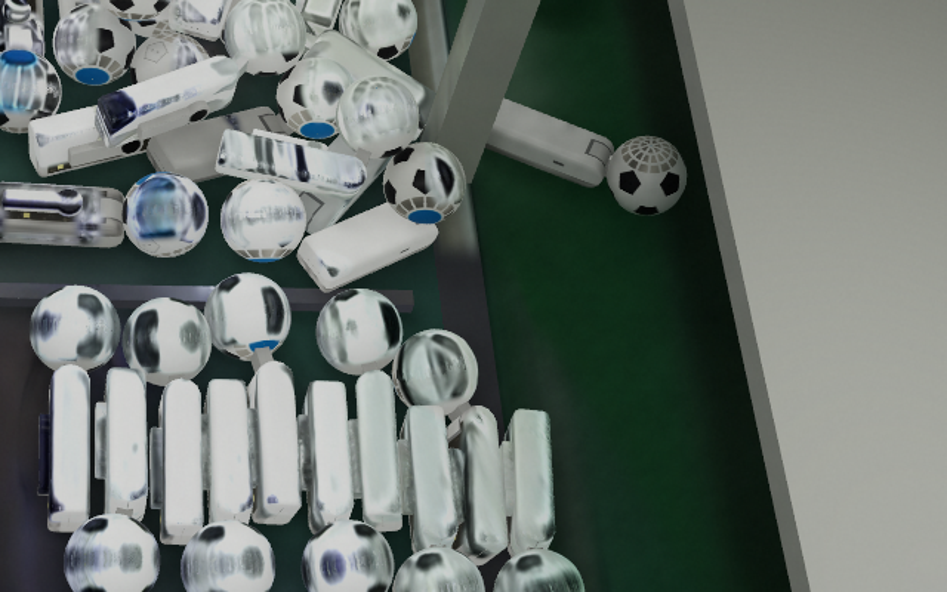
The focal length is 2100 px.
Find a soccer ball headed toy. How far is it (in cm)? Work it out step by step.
Location: (170, 354)
Endpoints: (167, 297), (167, 544)
Span in pixels = 544 − 297 = 247 px
Actual span ≈ 17.6 cm
Distance from the camera = focal length × actual span ÷ span in pixels = 2100 × 17.6 ÷ 247 = 149.6 cm
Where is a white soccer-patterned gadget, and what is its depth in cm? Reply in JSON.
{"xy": [579, 156], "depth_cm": 167.3}
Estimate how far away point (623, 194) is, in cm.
166.4
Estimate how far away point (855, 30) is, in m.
1.140
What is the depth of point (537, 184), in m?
1.697
